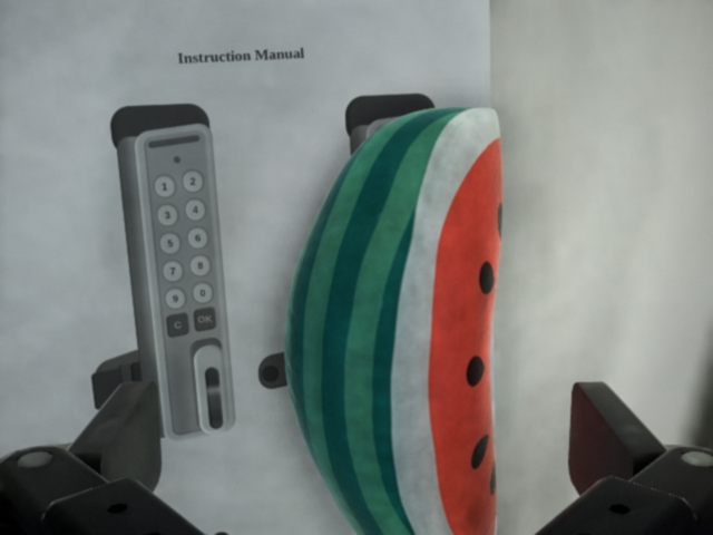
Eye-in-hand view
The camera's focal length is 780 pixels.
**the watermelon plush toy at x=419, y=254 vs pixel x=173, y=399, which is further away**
pixel x=173, y=399

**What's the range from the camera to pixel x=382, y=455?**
around 19.2 centimetres

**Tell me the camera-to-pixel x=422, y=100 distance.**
around 22.6 centimetres

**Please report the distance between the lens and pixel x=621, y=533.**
around 9.0 centimetres

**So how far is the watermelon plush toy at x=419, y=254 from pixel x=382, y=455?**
around 5.0 centimetres

